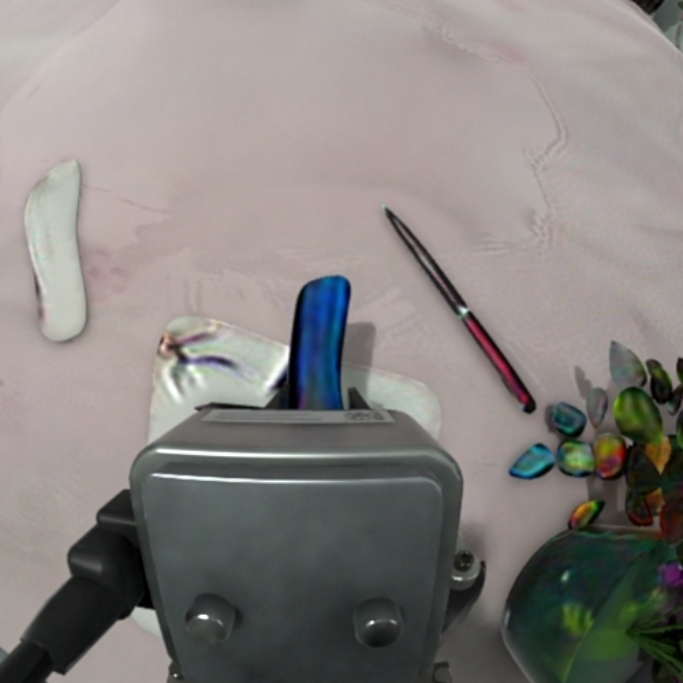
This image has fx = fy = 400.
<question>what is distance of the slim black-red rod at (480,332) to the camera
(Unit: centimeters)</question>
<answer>It's 29.1 cm away.</answer>
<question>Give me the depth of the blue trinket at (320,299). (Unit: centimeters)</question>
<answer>Its depth is about 18.9 cm.</answer>
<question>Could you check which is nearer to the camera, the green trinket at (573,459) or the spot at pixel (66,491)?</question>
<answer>Should be the spot at pixel (66,491).</answer>
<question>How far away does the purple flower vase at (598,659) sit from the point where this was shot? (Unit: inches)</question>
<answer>I'd say 7.2 in.</answer>
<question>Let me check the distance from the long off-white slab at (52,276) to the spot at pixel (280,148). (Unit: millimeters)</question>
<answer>Somewhere around 217 mm.</answer>
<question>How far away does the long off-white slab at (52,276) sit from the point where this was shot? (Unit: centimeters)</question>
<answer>The long off-white slab at (52,276) sits about 25.1 cm away.</answer>
